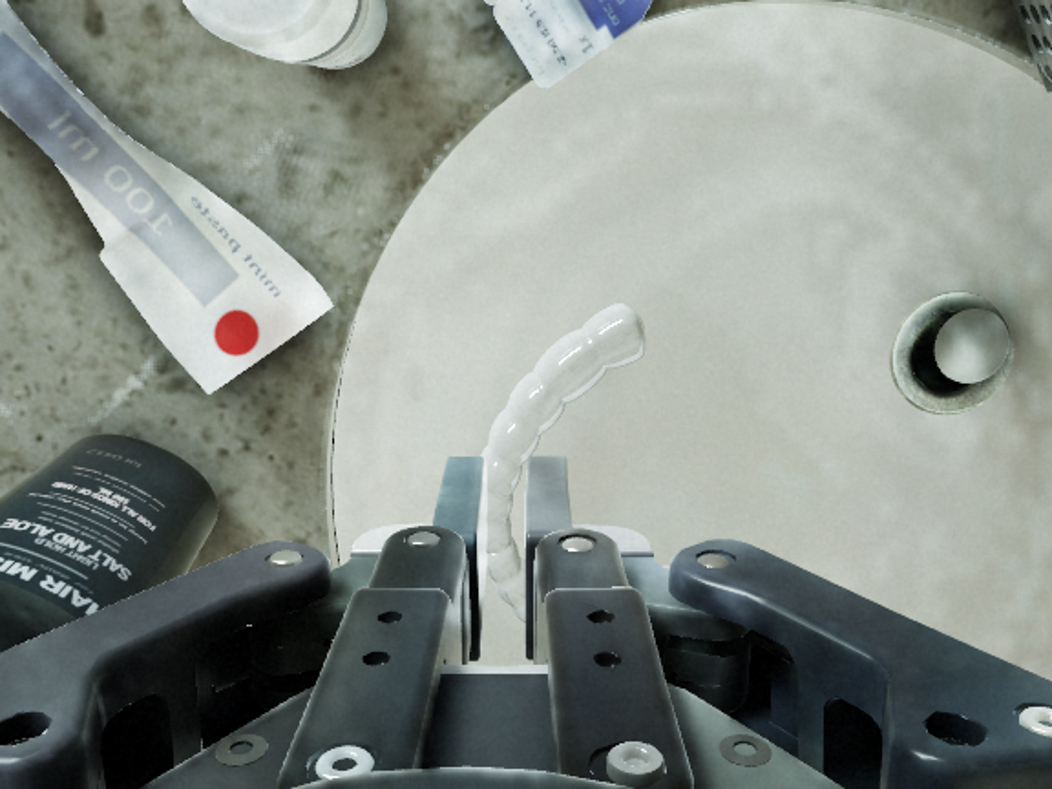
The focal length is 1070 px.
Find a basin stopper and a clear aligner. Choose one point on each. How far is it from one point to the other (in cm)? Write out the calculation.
Basin stopper: at (970, 340), depth ≈ 51.7 cm
Clear aligner: at (610, 342), depth ≈ 18.6 cm
Offset in the image plane ≈ 19.9 cm
Depth offset = 51.7 - 18.6 = 33.1 cm
Total distance = √(offset in the image plane² + depth offset²) = √(19.9² + 33.1²) = 38.6 cm
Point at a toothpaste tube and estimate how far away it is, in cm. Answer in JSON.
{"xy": [176, 287], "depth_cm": 34.3}
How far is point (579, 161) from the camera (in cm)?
44.2
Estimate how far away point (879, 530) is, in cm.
54.6
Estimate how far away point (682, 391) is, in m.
0.52
